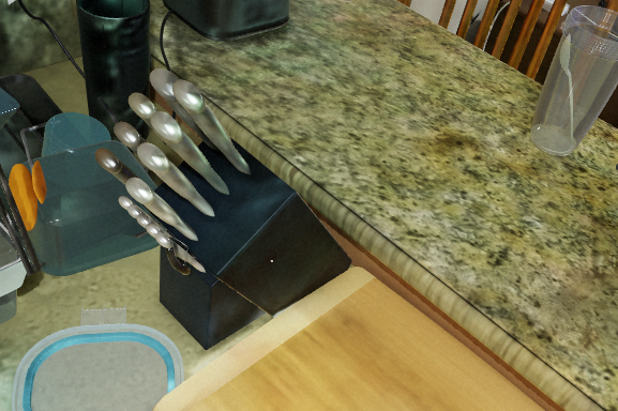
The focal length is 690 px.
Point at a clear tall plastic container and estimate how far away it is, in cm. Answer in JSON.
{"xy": [573, 82], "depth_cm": 90.2}
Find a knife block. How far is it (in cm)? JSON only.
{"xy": [207, 208], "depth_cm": 67.8}
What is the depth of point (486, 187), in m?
0.907
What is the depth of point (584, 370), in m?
0.712
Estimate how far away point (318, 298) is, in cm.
83.7
